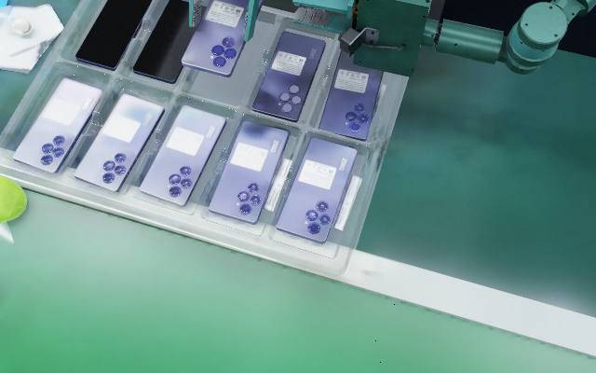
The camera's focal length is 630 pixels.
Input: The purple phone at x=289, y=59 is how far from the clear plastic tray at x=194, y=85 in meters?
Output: 0.165
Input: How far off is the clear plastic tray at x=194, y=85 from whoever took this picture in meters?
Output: 1.052
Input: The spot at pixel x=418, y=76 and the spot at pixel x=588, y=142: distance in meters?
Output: 0.286
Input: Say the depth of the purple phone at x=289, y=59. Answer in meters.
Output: 1.056
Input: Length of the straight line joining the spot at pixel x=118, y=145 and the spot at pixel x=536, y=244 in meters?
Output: 0.657
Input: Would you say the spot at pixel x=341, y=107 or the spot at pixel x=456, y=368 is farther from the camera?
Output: spot at pixel x=341, y=107
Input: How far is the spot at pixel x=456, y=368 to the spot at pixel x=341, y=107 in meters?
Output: 0.432
